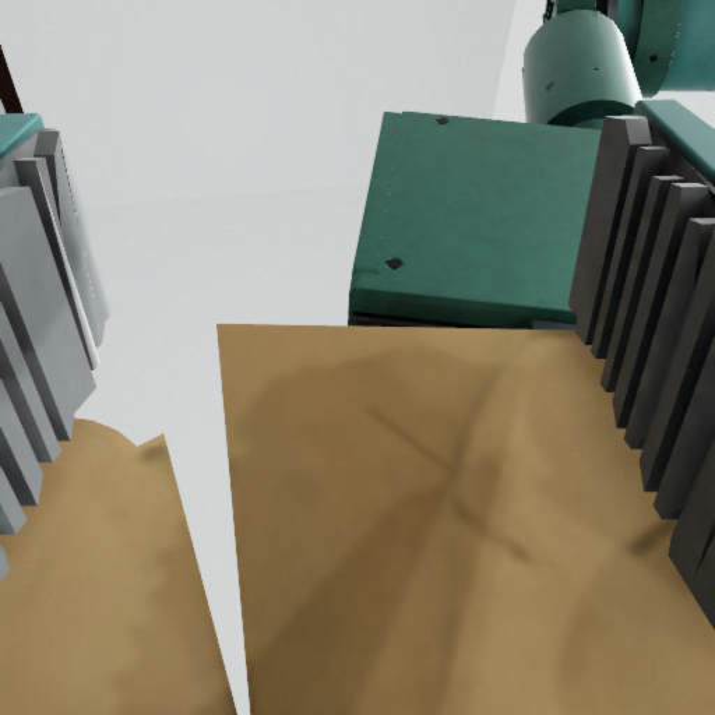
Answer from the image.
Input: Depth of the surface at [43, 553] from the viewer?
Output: I'd say 76 mm.
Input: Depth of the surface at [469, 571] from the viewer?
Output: I'd say 77 mm.
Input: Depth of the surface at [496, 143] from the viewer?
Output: I'd say 212 mm.
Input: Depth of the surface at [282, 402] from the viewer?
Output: I'd say 86 mm.
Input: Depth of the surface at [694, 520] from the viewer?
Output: I'd say 51 mm.
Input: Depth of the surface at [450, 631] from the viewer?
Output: I'd say 74 mm.
